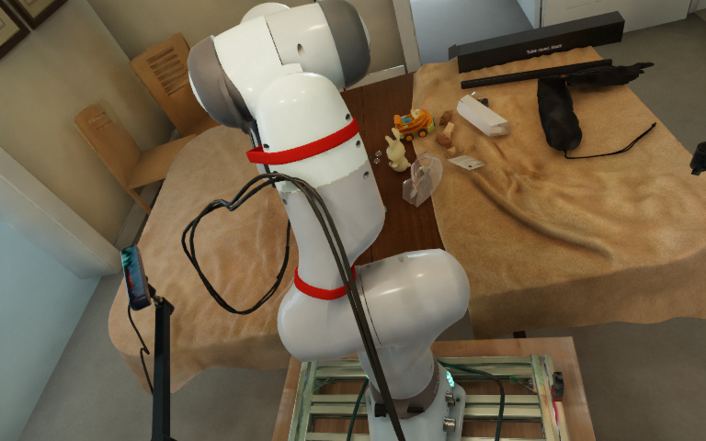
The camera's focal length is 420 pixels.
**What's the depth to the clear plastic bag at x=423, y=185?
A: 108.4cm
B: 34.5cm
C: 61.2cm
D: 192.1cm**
A

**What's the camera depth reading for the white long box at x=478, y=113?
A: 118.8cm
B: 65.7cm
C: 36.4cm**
A

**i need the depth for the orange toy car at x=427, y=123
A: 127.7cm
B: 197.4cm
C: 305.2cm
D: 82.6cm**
A

